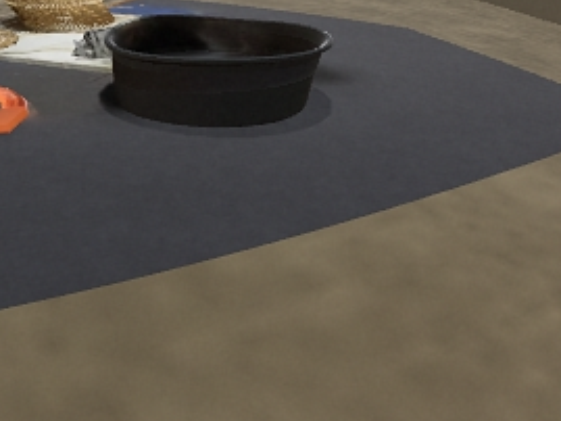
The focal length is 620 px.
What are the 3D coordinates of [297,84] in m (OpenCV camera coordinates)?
(0.034, -0.248, 1.204)

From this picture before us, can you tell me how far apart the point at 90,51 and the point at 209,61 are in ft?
1.68

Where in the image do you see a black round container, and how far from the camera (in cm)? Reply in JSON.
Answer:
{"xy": [251, 82], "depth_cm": 112.4}

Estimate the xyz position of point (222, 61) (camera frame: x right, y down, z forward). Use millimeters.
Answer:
(-102, -263, 1067)

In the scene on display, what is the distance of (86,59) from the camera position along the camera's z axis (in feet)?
4.75

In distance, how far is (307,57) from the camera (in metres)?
1.14

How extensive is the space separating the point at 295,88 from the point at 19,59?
72.6 cm

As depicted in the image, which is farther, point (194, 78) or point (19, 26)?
point (19, 26)

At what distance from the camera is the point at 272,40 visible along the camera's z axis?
1.43 metres

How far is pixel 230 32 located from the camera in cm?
144.1

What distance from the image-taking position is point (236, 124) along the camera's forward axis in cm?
117.2

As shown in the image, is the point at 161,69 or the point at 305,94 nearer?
the point at 161,69

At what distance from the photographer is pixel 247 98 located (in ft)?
3.76

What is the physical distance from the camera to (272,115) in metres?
1.20

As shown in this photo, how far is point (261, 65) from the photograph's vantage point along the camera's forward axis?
43.60 inches

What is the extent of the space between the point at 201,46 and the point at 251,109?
0.39 m

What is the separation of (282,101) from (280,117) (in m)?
0.04

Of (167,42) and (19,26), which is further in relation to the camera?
(19,26)
